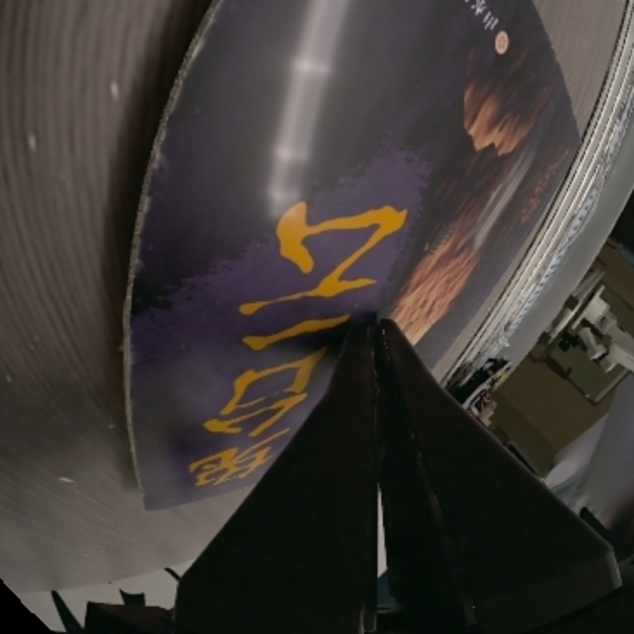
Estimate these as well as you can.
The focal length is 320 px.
range to the spot at pixel column 501, row 139 (cm)	6
the dark book near column 432, row 64 depth from viewpoint (cm)	4
distance camera to the spot at pixel column 354, row 324 (cm)	9
the spot at pixel column 598, row 26 depth (from camera) (cm)	5
the spot at pixel column 511, row 89 camera range (cm)	5
depth at the spot at pixel column 120, row 508 (cm)	12
